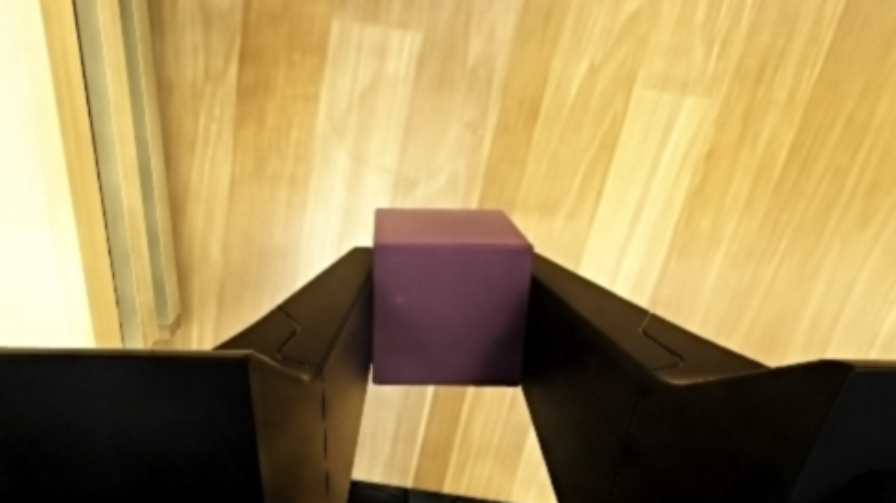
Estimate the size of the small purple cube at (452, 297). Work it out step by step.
Real span: about 2.5 cm
Edge pixels: (372, 297), (528, 297)
Span in pixels = 528 - 372 = 156 px
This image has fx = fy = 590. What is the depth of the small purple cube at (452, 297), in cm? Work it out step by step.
Distance = focal length * real span / span in pixels = 590 * 2.5 / 156 = 9.5 cm
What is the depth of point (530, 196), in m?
0.192
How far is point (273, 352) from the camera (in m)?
0.067
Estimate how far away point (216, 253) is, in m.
0.200
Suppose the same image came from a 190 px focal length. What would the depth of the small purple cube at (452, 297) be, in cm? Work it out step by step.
Distance = focal length * real span / span in pixels = 190 * 2.5 / 156 = 3.0 cm
